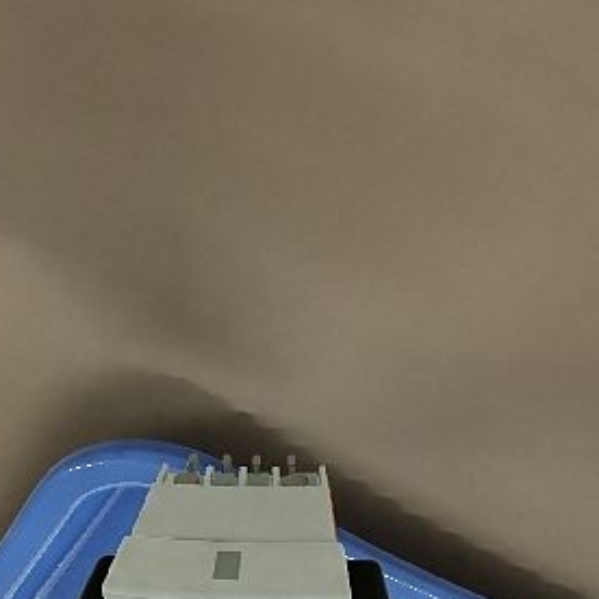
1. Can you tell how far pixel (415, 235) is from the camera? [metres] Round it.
The photo places pixel (415, 235) at a depth of 0.15m.
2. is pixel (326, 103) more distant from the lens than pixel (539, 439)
no
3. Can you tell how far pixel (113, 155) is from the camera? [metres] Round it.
The distance from the camera to pixel (113, 155) is 0.14m.
